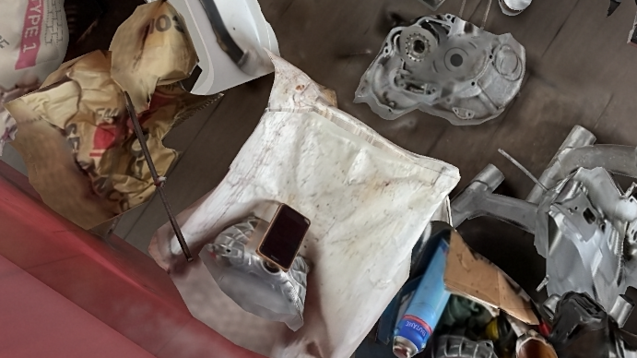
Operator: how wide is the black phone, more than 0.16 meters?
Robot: No.
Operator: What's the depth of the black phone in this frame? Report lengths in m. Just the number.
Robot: 1.97
